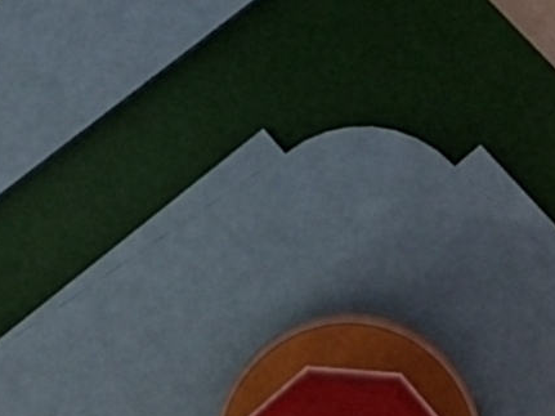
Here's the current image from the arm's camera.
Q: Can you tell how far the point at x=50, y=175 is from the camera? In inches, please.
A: about 9.8 in
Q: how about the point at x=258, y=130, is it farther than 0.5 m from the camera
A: no
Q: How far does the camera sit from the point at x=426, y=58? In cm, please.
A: about 24.7 cm
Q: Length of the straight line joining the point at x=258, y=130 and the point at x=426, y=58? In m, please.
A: about 0.049 m
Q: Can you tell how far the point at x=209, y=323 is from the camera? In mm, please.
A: about 233 mm
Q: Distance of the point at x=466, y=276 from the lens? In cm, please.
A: about 23.0 cm
